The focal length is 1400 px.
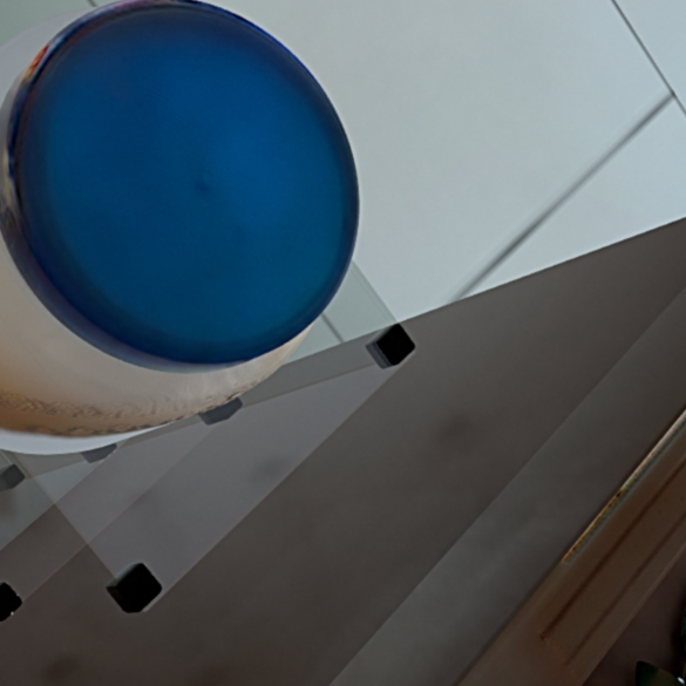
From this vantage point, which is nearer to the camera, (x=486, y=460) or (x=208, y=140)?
(x=208, y=140)

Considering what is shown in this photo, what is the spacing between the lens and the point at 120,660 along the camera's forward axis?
63.7 centimetres

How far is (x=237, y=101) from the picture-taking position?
45.4cm

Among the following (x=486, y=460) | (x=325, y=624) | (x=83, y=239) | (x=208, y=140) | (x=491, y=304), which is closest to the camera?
(x=83, y=239)

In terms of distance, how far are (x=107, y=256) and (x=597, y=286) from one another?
31.3cm

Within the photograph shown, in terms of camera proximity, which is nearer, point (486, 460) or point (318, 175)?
point (318, 175)

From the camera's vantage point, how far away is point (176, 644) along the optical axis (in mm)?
604

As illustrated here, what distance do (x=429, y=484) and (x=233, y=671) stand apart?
0.362 ft

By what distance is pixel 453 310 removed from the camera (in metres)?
0.823

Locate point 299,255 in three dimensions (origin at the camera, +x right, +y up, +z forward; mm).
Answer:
(-14, 28, 454)

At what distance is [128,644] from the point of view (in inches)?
25.65

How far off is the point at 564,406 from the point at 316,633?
0.133 metres

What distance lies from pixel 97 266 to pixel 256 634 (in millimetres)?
192

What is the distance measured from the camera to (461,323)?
2.565 ft

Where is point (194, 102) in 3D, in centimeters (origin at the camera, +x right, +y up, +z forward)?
(-4.7, 7.6, 44.6)

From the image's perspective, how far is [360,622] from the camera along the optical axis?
0.490 m

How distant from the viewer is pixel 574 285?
0.698 metres
